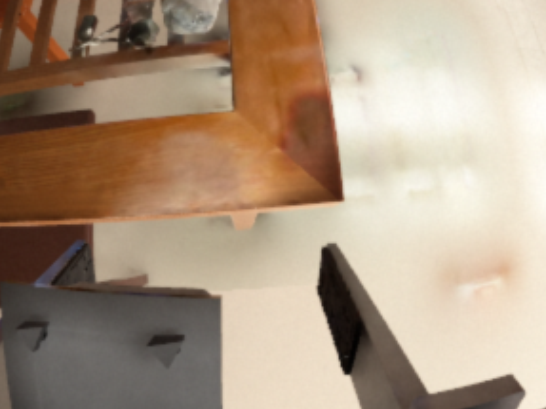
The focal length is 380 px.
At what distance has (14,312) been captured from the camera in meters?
0.036

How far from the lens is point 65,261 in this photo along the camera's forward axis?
12.6 centimetres

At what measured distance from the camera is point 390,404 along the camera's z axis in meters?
0.078

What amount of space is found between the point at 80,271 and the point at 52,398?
110mm

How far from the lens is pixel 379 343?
3.70 inches

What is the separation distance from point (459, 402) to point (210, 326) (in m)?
0.059

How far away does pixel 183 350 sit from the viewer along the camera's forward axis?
0.124ft

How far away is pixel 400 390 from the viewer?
0.253 ft

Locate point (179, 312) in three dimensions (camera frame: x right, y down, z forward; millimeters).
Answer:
(-10, 12, 38)

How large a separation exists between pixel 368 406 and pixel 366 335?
2.0 cm

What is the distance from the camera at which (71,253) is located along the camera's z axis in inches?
5.20

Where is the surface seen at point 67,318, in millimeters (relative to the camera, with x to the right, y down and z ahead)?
(-23, 13, 37)

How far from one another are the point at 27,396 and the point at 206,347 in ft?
0.080

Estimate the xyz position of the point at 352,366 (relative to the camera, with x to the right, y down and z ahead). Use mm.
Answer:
(25, 51, 110)

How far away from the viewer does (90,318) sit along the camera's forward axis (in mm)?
37

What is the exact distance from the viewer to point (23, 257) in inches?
23.04
